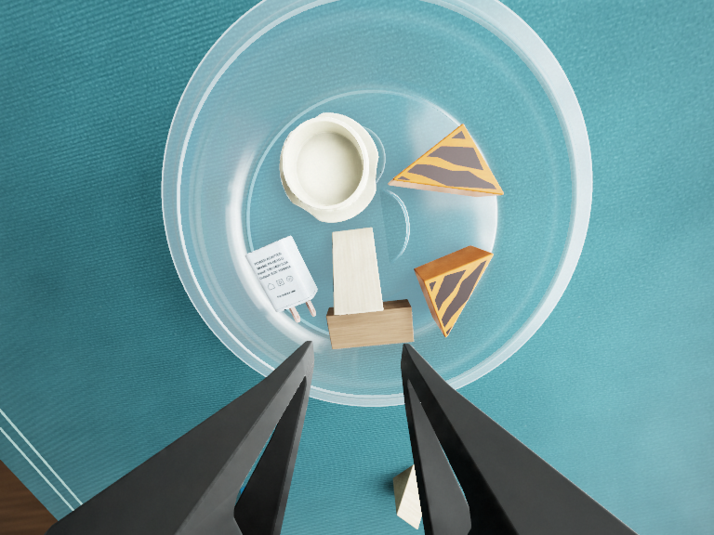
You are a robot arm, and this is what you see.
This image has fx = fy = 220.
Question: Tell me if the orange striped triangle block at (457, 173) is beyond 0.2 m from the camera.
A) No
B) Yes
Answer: A) No

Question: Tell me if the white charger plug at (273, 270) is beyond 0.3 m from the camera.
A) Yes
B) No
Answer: B) No

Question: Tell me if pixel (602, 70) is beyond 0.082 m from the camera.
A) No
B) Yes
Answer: B) Yes

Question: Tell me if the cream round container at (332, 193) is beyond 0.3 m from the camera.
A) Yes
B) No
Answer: B) No

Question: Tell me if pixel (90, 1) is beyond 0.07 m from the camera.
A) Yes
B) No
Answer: A) Yes

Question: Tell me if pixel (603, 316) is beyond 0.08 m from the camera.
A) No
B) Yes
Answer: B) Yes

